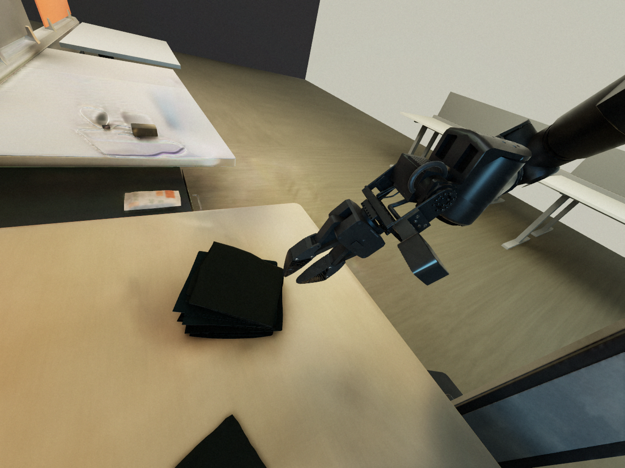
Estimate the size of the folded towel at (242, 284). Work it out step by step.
True size ≈ 17.2 cm
Edges: (195, 270), (279, 295)
Apparent size = √((279 − 195)² + (295 − 270)²) = 88 px
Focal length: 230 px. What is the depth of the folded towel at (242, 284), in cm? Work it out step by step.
Depth = focal length × true size ÷ apparent size = 230 × 17.2 ÷ 88 = 45.0 cm
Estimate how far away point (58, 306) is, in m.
0.404
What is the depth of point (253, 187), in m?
2.210
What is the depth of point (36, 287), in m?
0.419
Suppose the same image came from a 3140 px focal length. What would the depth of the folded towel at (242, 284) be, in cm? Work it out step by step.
Depth = focal length × true size ÷ apparent size = 3140 × 17.2 ÷ 88 = 613.7 cm
